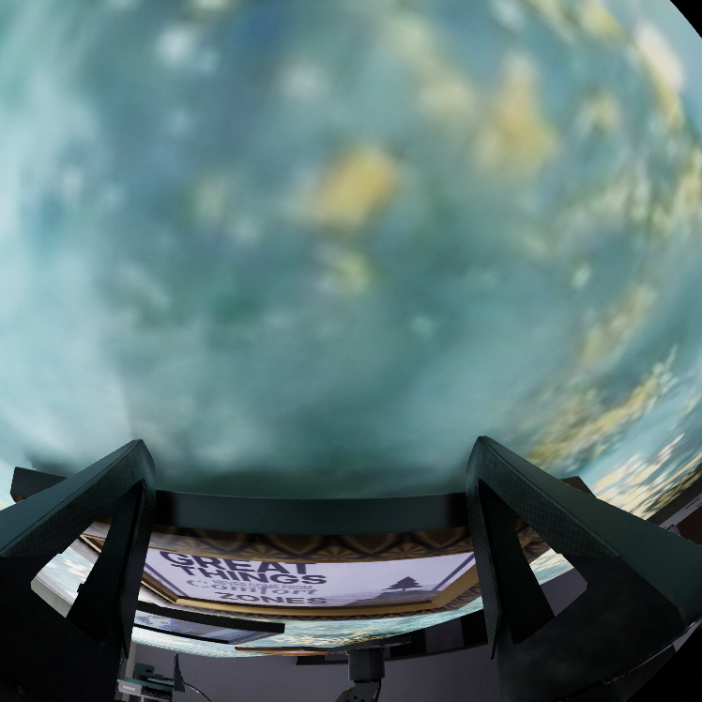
Ignoring sideways offset, the surface at <153, 576> is ahead of the fingertips along the gripper's pointing direction by 0.007 m.
To line up with the surface at <401, 603>, the gripper must shift right.
To point right at the surface at <153, 576>, I need to shift 0.080 m to the left and 0.103 m down.
To be in line with the surface at <396, 608>, the fingertips should slide 0.055 m to the right.
